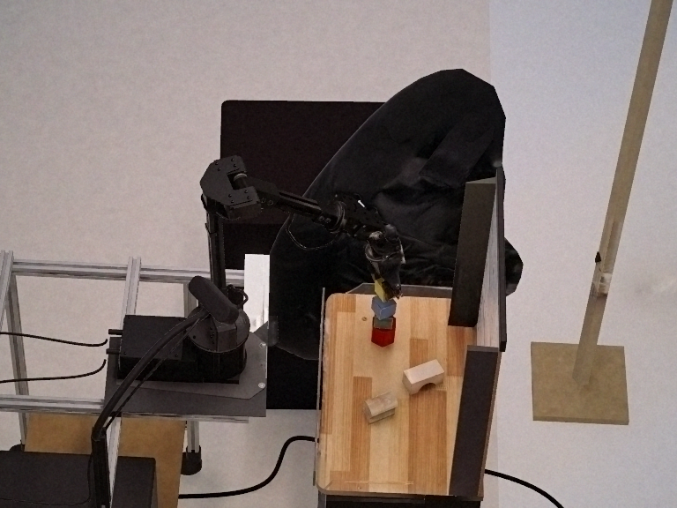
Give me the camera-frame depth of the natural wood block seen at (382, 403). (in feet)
~11.2 feet

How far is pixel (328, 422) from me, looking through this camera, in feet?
~11.2 feet

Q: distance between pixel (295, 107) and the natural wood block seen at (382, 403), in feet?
~2.3 feet

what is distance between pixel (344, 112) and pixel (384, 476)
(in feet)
~2.7 feet

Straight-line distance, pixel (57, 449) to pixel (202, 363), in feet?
~1.8 feet

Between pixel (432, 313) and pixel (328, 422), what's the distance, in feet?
~0.9 feet

